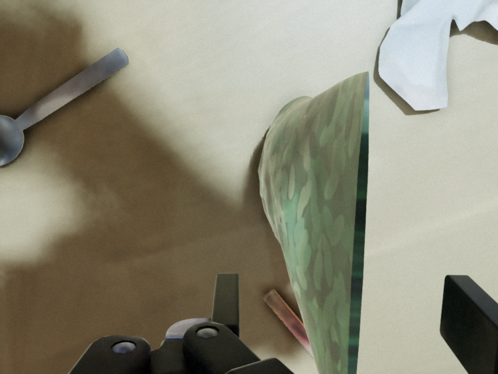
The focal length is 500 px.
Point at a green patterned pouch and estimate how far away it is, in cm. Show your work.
Position in the image: (316, 245)
Opposite edges: (310, 346), (314, 96)
Size in pixels = sqrt((314 - 310)^2 + (346 - 96)^2) = 250 px
Actual size ≈ 12.0 cm
Depth = focal length * actual size / size in pixels = 500 * 12.0 / 250 = 24.0 cm
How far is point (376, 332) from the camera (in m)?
0.402
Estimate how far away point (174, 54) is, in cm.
35.4
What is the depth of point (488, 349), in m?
0.131
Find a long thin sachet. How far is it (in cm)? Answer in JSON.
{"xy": [298, 331], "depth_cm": 39.5}
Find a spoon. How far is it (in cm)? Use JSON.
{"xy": [108, 67], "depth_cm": 35.3}
